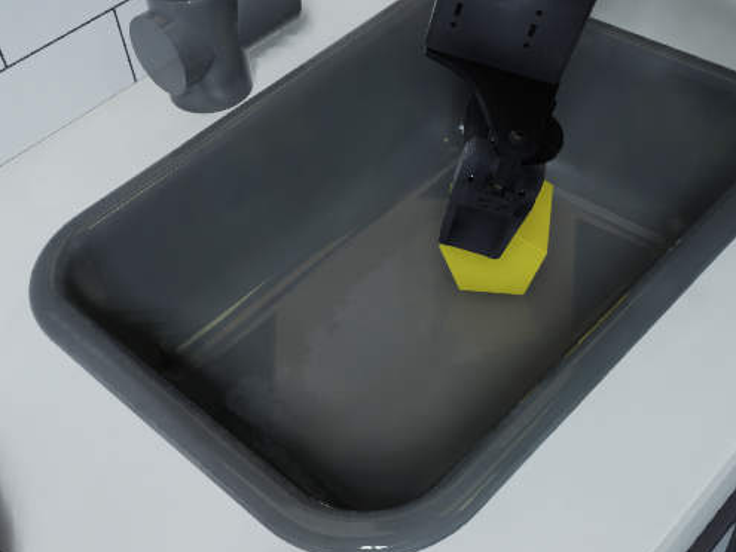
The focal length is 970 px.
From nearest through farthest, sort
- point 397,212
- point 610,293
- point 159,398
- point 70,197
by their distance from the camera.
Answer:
point 159,398 < point 70,197 < point 610,293 < point 397,212

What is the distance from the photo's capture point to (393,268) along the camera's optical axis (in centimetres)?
40.0

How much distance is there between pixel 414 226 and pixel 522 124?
0.120 m

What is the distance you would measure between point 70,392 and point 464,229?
14.6cm

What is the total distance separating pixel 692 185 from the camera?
1.265 ft

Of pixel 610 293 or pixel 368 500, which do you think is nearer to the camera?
pixel 368 500

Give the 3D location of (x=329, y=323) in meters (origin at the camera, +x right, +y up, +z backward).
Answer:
(-0.015, -0.019, -0.382)

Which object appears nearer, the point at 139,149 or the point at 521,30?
the point at 521,30

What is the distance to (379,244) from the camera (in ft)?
1.347

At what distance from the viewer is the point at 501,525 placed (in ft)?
0.814

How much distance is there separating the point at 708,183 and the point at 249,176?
17.9cm

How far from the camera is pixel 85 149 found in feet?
1.223

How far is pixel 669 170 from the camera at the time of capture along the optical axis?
1.279 feet

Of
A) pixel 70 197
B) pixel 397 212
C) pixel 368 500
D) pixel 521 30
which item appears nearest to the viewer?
pixel 521 30

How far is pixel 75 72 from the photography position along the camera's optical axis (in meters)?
0.376

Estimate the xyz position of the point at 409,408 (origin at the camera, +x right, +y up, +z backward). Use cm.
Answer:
(1.5, -4.8, -35.1)

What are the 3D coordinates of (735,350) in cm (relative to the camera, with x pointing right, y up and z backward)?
(10.6, -2.2, -28.1)

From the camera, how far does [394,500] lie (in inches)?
12.79

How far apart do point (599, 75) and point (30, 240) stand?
0.756 feet

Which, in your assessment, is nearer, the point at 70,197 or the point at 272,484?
the point at 272,484

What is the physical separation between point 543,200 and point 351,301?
0.281 feet

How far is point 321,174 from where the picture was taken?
1.332 feet

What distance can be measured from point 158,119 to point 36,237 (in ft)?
0.237
